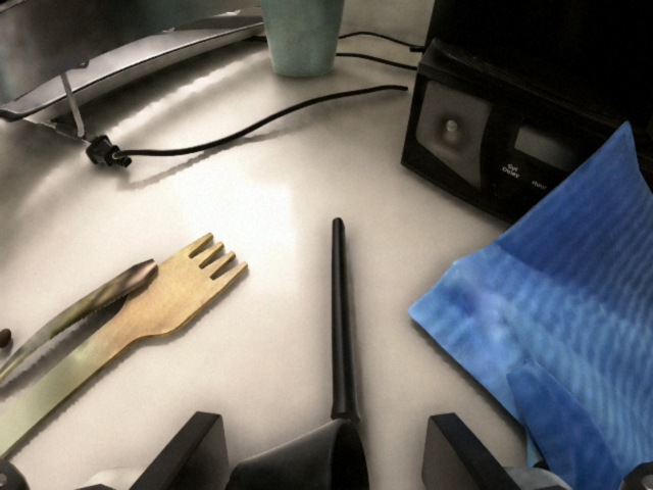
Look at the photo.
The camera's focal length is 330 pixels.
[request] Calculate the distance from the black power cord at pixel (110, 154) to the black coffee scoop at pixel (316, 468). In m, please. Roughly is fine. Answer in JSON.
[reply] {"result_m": 0.19}
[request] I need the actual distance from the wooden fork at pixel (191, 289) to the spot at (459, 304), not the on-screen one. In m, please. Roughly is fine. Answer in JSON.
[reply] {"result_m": 0.09}
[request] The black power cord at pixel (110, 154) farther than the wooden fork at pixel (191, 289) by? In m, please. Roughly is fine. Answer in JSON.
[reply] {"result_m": 0.05}
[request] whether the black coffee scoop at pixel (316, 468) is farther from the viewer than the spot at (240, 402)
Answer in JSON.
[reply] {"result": false}
